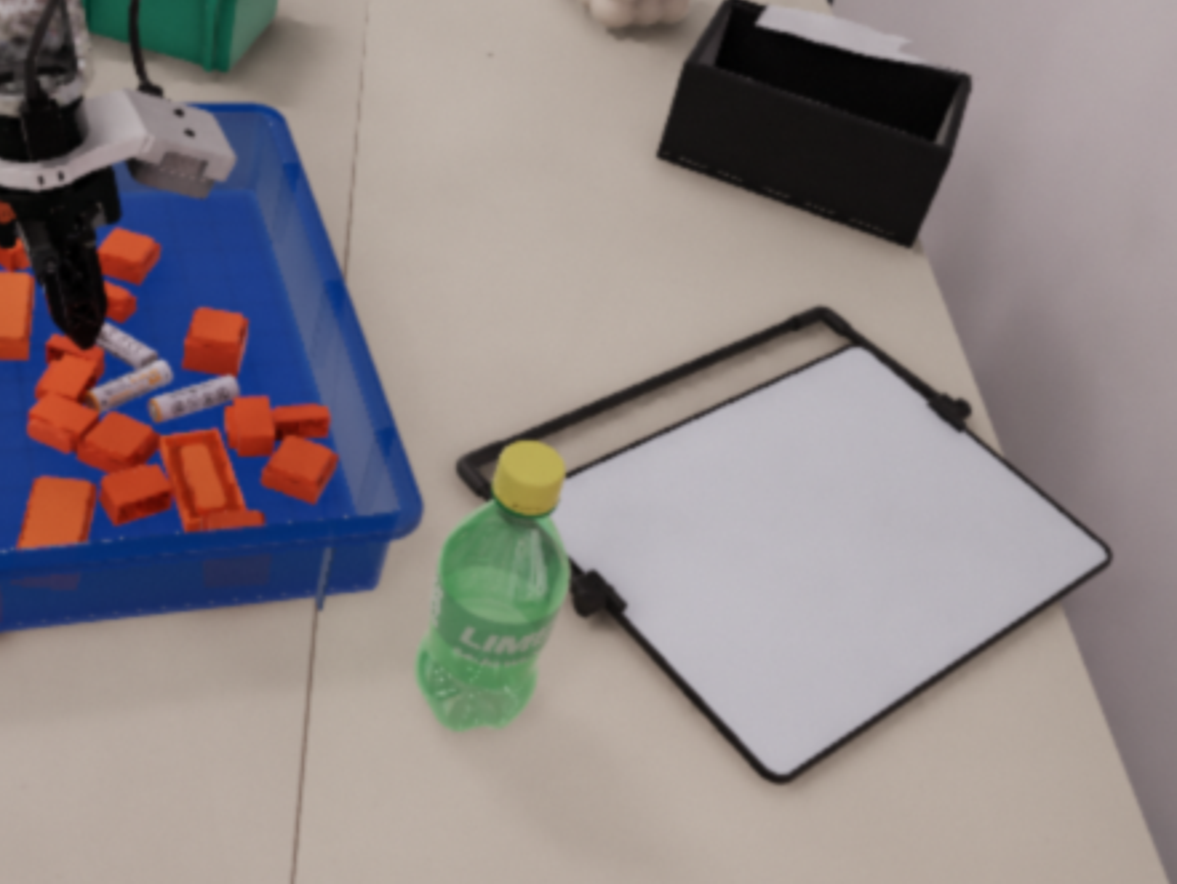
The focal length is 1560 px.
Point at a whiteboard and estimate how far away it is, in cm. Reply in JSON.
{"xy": [791, 610], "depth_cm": 82.1}
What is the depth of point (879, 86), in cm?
117.7
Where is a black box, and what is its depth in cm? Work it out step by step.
Location: (748, 94)
Edges: (681, 75), (950, 165)
Size in the image = √((950 − 681)² + (165 − 75)²) = 284 px
Physical size ≈ 19.5 cm
Depth = focal length × physical size ÷ size in the image = 1560 × 19.5 ÷ 284 = 107.1 cm
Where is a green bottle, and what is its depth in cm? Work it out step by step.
Location: (513, 615)
Edges: (432, 592), (552, 632)
Size in the image = √((552 − 432)² + (632 − 592)²) = 126 px
Physical size ≈ 5.5 cm
Depth = focal length × physical size ÷ size in the image = 1560 × 5.5 ÷ 126 = 68.1 cm
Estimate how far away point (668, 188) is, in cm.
112.6
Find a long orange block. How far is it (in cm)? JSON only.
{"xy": [193, 474], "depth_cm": 80.8}
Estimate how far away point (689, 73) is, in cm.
110.4
